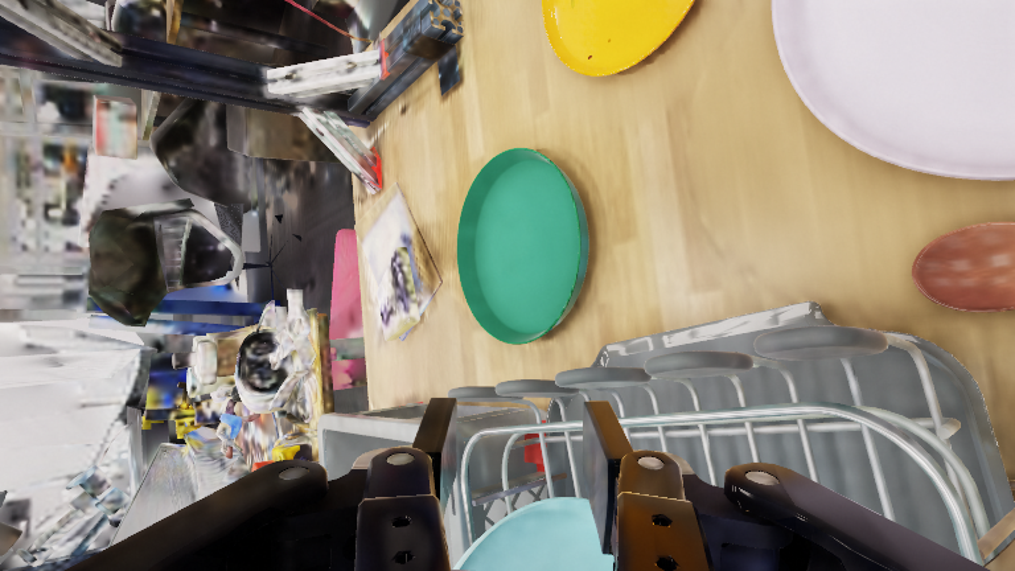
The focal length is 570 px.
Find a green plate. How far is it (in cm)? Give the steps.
Pixel: (501, 270)
Endpoints: (523, 148), (523, 343)
Size in the image = 343 - 148 = 195 px
True size ≈ 18.3 cm
Distance = focal length · true size / size in the image = 570 · 18.3 / 195 = 53.5 cm
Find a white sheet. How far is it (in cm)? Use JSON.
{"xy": [382, 239], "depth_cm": 78.7}
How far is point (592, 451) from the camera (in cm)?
13.8
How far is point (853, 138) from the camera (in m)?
0.306
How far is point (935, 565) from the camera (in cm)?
7.7
